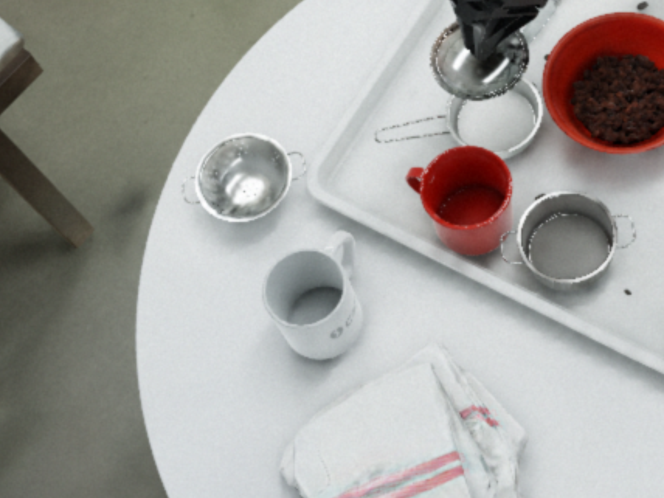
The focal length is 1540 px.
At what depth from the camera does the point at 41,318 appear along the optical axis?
243.1cm

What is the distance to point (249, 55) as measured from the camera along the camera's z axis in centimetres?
169.3

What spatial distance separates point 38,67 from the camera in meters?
2.184

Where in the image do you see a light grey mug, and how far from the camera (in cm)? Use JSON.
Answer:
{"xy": [304, 297], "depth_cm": 156.1}

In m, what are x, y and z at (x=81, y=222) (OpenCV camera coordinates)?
(-0.388, -0.043, 2.425)

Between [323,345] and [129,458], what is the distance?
89.3 cm

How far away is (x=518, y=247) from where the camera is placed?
1497mm

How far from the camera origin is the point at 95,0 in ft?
8.670

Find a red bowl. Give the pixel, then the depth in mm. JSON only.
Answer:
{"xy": [615, 30], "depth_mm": 1568}

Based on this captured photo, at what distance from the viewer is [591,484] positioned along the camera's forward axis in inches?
56.73

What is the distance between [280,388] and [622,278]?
355 mm

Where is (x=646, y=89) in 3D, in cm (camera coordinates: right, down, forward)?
(32.3, -16.4, 155.7)

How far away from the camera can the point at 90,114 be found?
100.66 inches

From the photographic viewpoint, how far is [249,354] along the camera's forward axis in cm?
155.6
